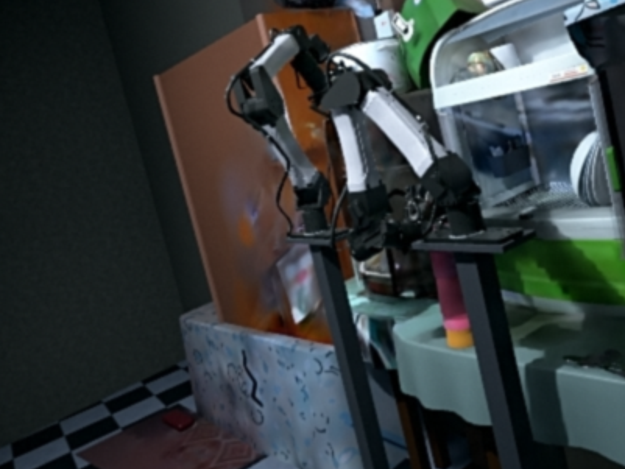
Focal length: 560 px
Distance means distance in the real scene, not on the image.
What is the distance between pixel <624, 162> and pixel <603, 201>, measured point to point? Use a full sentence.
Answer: The distance from pixel <624, 162> to pixel <603, 201> is 0.15m.
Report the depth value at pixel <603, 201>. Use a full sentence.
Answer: The distance from the camera to pixel <603, 201> is 1.28m.
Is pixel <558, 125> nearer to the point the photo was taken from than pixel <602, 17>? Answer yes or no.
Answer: No.
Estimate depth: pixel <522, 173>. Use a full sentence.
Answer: In this image, the depth of pixel <522, 173> is roughly 1.65m.
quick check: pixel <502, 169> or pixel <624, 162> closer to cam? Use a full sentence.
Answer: Comparing how far pixel <502, 169> and pixel <624, 162> are from the camera, the nearer is pixel <624, 162>.
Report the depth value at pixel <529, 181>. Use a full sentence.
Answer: The picture puts pixel <529, 181> at a depth of 1.66m.
